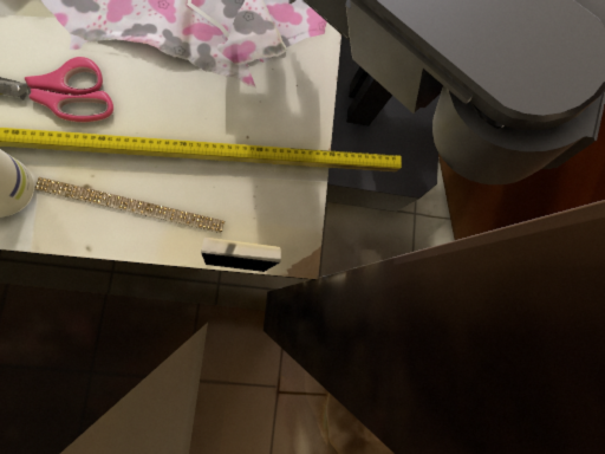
**Distance of the yellow measuring tape at (49,143) from the lens (centimeters)?**
51.8

**What's the depth to the pink handled scissors at (14,88) (centimeters)?**
53.1

**Let me know the depth of the small cloud fabric offcut at (251,24). Measure in centimeters.**
60.5

**How far does the gold rhinestone strip at (60,190) lie from the point of view of this shot (centimeters)?**
52.4

**Of the white rectangular block at (259,254) and pixel (216,20), which has the smaller depth?**
white rectangular block at (259,254)

**Can you tell how far pixel (546,363) is from the camera (centimeters)?**
16.3

**By how much does the camera's distance to pixel (305,176) exceed its distance to pixel (501,247) (centimeters)?**
38.6

**Which is farther out, pixel (229,281) or pixel (327,10)?**
pixel (229,281)

